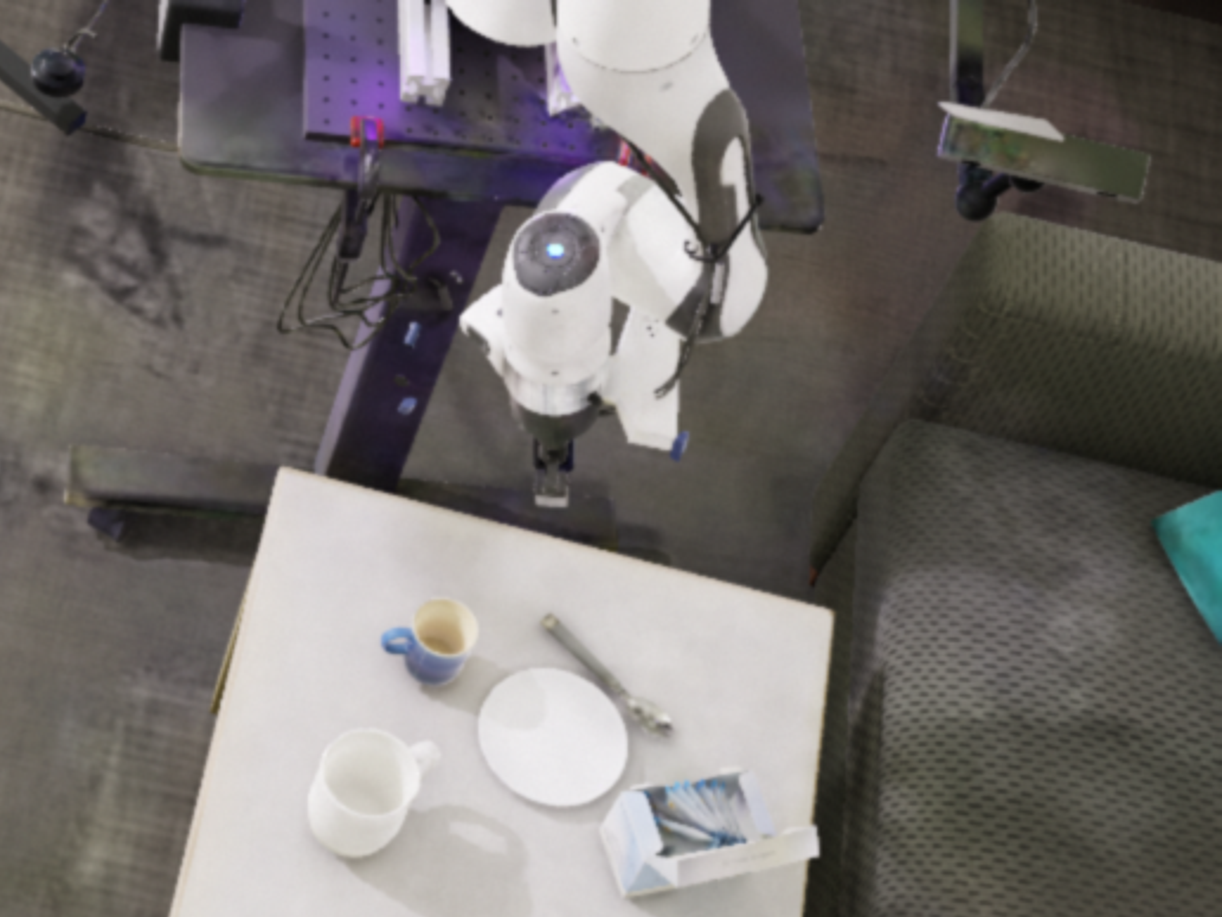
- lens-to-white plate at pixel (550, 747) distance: 2.55 m
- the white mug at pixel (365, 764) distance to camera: 2.47 m
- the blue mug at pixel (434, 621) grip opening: 0.08 m
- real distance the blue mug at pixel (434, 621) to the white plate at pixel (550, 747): 0.16 m
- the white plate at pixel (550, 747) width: 0.14 m
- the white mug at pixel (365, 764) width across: 0.08 m
